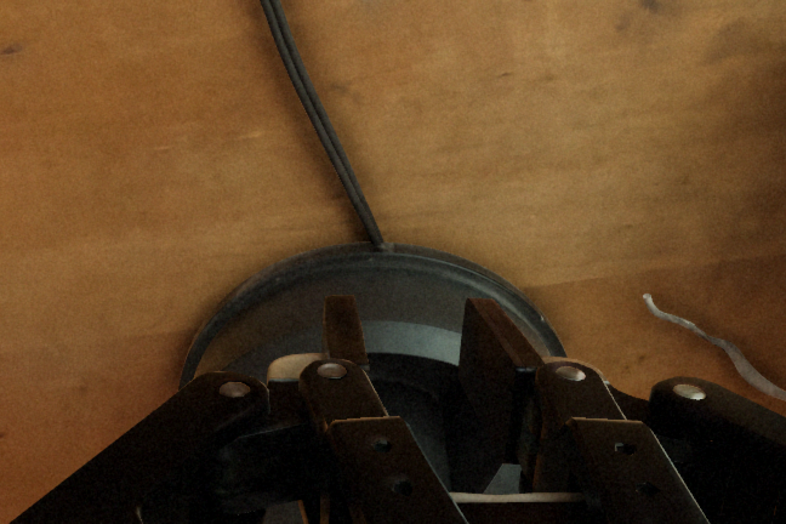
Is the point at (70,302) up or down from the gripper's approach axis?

Move the gripper down.

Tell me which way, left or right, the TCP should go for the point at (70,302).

Left, no doubt.

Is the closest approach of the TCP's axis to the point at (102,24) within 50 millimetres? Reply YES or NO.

NO

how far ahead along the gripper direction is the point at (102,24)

108 millimetres forward.

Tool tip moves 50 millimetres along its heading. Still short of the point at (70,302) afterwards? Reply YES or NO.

YES

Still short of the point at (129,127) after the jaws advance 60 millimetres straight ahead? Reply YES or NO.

YES

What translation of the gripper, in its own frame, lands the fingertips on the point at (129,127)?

It's 83 millimetres left, 34 millimetres up and 114 millimetres forward.

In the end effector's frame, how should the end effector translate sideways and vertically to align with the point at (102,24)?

You'd move 88 millimetres left and 70 millimetres up.

